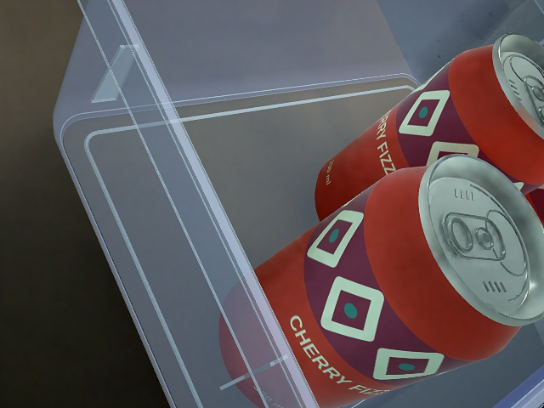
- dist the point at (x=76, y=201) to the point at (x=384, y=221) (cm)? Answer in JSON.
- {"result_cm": 13.4}
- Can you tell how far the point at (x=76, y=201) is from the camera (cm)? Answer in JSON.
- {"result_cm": 25.9}
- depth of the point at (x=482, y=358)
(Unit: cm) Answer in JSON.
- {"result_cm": 19.0}
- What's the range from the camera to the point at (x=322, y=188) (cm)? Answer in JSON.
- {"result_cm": 31.5}
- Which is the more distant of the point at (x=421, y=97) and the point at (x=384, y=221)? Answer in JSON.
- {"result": "point at (x=421, y=97)"}
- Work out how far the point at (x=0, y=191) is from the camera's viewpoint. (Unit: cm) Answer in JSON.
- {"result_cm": 24.4}
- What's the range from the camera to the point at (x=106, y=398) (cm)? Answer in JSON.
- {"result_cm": 23.1}
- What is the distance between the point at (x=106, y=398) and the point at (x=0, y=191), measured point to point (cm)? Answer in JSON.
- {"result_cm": 8.8}
